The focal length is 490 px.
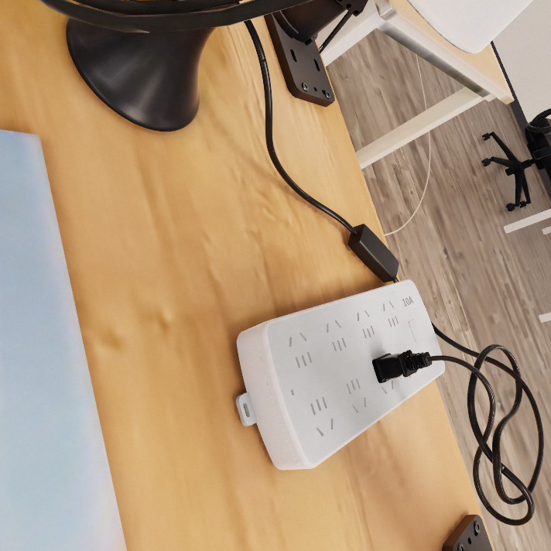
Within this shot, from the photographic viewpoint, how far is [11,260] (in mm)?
238

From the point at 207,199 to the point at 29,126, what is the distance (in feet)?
0.397

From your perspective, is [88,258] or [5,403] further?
[88,258]

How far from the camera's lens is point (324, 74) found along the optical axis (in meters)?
0.523

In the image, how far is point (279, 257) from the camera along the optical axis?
0.390 m

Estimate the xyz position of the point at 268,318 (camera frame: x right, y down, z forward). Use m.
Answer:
(-0.004, 0.030, 0.359)

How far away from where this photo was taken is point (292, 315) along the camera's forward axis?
331 mm

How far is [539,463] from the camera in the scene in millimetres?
365

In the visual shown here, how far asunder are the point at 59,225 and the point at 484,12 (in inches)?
9.08

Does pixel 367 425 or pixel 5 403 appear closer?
pixel 5 403

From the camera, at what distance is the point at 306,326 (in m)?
0.338

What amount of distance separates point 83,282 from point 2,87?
0.381 feet

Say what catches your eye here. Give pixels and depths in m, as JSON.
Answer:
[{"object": "inline cable switch", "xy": [376, 264], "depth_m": 0.466}, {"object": "white power strip", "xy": [314, 354], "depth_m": 0.334}, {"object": "black power plug", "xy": [393, 369], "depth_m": 0.368}]

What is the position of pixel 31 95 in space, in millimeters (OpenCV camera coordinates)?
(-139, -103, 279)

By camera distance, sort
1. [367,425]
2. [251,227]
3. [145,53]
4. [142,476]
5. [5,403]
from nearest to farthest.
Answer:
[5,403]
[142,476]
[145,53]
[367,425]
[251,227]

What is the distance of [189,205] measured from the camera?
1.112ft

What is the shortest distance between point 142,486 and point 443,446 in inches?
12.49

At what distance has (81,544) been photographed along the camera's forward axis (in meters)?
0.224
